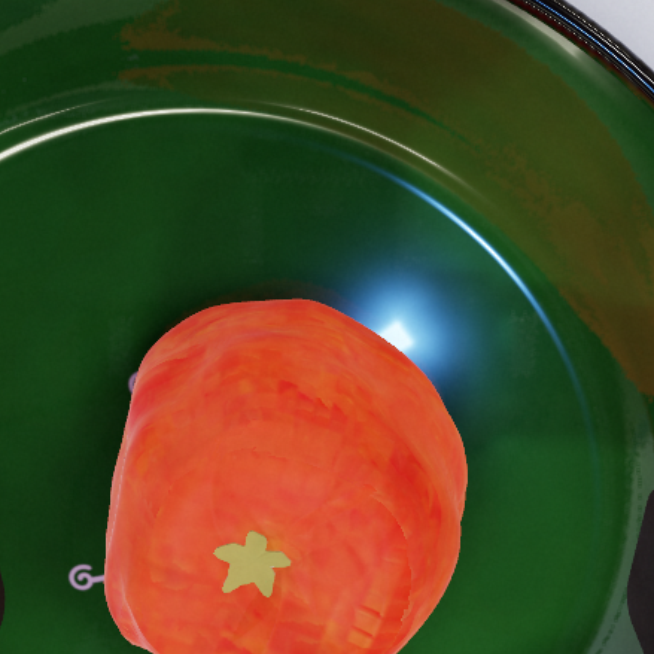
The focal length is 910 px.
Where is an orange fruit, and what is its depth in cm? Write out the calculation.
Position in the image: (297, 516)
Endpoints: (117, 459), (460, 538)
Apparent size = √((460 - 117)² + (538 - 459)²) = 352 px
Actual size ≈ 5.4 cm
Depth = focal length × actual size / apparent size = 910 × 5.4 / 352 = 14.0 cm
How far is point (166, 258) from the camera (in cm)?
17.0
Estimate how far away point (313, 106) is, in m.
0.161
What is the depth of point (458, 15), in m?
0.138
